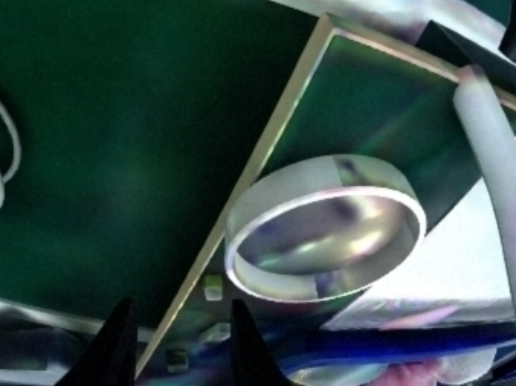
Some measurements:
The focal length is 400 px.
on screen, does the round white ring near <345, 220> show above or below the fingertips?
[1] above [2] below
[1] above
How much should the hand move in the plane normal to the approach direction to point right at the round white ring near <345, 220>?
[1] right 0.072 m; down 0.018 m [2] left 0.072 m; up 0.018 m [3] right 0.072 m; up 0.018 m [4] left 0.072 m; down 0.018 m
[1] right 0.072 m; down 0.018 m
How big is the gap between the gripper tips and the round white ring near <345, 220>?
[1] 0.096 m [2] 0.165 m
[1] 0.096 m
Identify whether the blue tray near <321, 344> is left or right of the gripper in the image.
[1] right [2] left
[1] right
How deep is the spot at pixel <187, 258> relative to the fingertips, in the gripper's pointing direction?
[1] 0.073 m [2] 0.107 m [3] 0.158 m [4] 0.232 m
[3] 0.158 m
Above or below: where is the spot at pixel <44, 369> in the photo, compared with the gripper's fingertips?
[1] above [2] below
[2] below
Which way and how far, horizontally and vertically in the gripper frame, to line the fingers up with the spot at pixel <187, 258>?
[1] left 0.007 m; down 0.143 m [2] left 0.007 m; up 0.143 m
[1] left 0.007 m; down 0.143 m
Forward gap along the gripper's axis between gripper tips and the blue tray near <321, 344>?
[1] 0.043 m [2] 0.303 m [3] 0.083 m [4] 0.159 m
[3] 0.083 m
